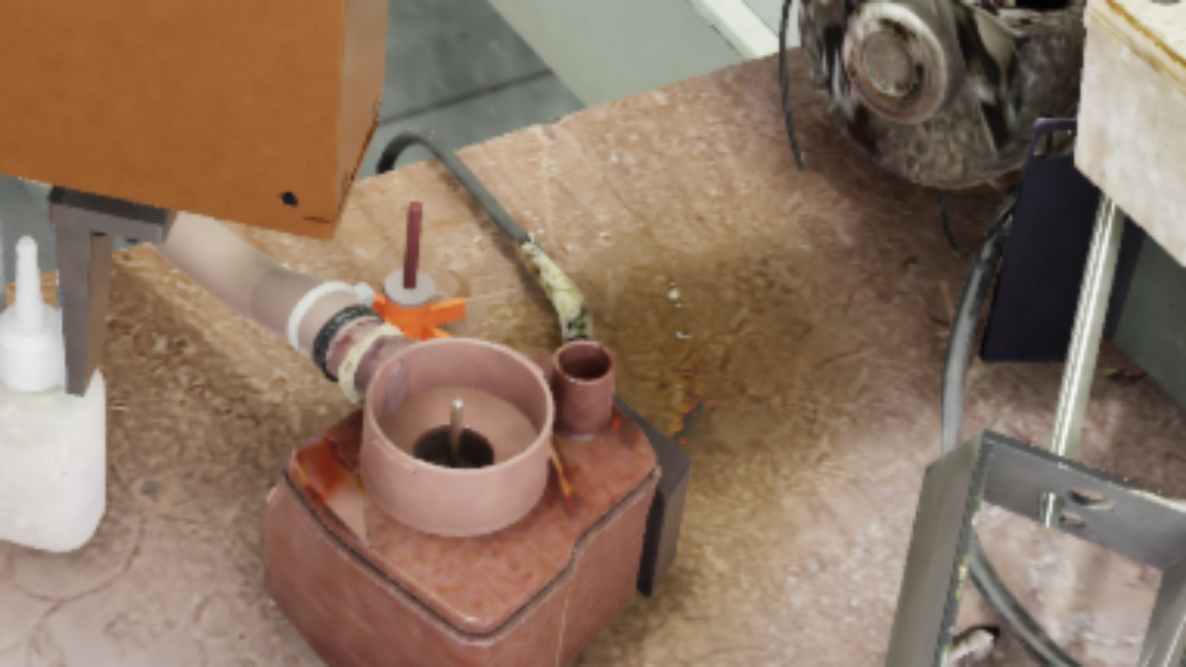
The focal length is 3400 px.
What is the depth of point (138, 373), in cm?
89.8
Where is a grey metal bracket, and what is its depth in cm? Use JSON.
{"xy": [985, 454], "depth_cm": 77.0}
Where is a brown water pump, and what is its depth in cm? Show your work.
Pixel: (541, 547)
Endpoints: (320, 660), (614, 366)
Apparent size = sqrt((614 - 320)^2 + (660 - 366)^2) = 416 px
Physical size: about 10.2 cm
Depth = focal length * physical size / apparent size = 3400 * 10.2 / 416 = 83.4 cm
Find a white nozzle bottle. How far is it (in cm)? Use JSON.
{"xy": [45, 432], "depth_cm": 82.0}
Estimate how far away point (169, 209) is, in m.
0.753
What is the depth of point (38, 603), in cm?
84.4
